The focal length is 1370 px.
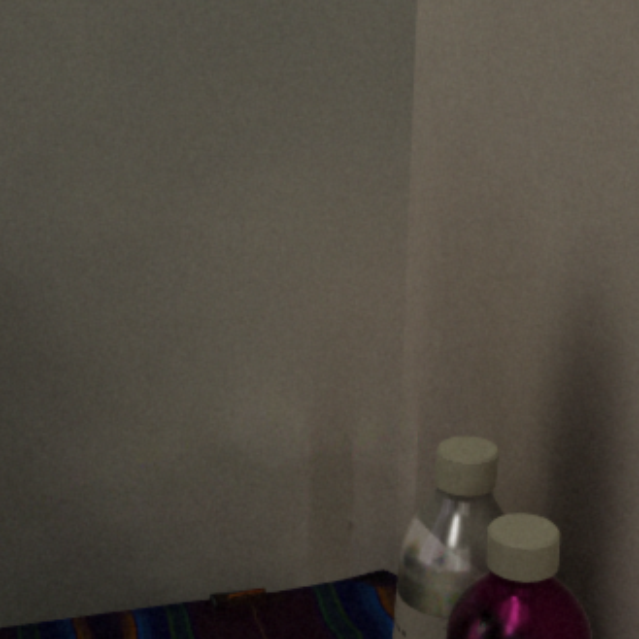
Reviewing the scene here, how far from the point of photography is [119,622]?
115.1 centimetres

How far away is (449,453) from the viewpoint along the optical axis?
0.856 m

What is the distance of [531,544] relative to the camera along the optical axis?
2.493ft

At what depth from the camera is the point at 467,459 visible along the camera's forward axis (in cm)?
84.8

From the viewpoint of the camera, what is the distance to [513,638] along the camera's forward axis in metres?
0.764

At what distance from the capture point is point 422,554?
86.3 cm

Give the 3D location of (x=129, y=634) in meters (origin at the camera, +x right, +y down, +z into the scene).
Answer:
(-0.158, 0.262, 1.134)

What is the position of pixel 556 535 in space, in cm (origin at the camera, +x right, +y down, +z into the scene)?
(13.5, 12.3, 77.1)

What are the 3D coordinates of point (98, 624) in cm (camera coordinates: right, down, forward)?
(-18.6, 25.6, 114.8)

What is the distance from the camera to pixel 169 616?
1161 millimetres

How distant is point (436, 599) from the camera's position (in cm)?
86.2

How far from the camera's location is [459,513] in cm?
85.8
